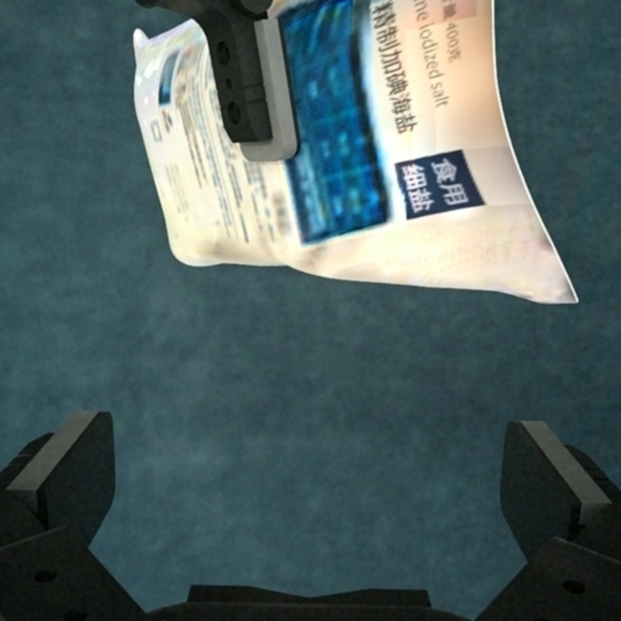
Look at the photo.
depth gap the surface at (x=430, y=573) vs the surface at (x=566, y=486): 27 cm
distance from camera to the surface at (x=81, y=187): 37 cm
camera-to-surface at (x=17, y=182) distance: 37 cm
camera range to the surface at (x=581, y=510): 11 cm
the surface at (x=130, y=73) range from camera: 37 cm
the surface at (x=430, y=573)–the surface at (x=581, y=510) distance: 30 cm
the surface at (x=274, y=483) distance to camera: 38 cm
